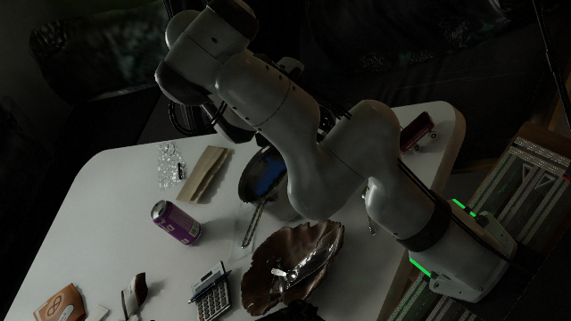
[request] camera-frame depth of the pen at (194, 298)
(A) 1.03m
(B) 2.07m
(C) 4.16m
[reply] (C) 4.16m
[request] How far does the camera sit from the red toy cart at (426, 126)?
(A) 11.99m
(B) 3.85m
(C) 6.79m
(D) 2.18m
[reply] (B) 3.85m
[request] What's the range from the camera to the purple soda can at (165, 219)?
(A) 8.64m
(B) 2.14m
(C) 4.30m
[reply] (C) 4.30m
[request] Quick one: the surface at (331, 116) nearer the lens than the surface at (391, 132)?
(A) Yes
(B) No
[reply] (B) No
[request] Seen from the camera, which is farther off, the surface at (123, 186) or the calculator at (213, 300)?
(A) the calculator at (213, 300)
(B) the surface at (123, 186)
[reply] (B) the surface at (123, 186)
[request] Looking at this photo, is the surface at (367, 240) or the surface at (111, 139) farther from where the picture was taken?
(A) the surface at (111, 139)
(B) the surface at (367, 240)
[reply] (A) the surface at (111, 139)
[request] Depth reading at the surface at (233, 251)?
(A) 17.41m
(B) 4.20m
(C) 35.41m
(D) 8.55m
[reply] (B) 4.20m
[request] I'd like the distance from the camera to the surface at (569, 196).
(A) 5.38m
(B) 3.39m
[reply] (B) 3.39m
